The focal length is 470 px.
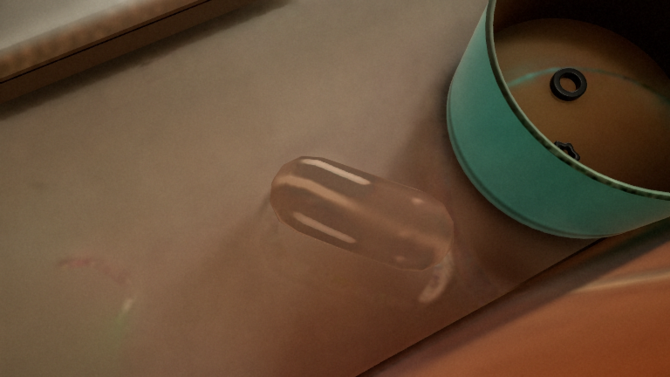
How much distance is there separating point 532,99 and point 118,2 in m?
0.13

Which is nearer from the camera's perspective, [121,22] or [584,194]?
[584,194]

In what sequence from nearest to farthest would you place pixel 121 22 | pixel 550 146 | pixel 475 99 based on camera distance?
1. pixel 550 146
2. pixel 475 99
3. pixel 121 22

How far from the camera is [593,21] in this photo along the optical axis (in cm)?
16.0

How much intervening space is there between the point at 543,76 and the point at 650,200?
0.220 ft

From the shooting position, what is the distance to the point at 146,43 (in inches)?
6.13

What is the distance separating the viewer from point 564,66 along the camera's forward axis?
15.7 cm

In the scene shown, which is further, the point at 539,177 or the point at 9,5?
the point at 9,5

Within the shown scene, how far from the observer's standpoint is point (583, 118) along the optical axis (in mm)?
151

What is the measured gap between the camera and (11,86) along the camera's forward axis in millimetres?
146

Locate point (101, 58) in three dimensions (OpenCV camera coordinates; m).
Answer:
(-0.076, -0.042, 0.152)

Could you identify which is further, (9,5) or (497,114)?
(9,5)

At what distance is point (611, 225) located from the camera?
12.4cm

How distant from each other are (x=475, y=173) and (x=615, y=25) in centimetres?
7.5

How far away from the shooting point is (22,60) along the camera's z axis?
14.0 cm

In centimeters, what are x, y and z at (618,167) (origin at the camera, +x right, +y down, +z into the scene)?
(8.9, -0.6, 14.6)

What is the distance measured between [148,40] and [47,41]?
29 millimetres

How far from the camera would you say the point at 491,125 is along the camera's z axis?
11.8 cm

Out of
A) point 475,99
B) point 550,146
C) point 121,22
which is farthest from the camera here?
point 121,22

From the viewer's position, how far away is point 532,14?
0.520 feet

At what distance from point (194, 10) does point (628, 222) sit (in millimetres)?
141

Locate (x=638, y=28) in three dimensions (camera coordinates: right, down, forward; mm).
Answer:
(99, -52, 153)

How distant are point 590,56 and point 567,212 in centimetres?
6.7
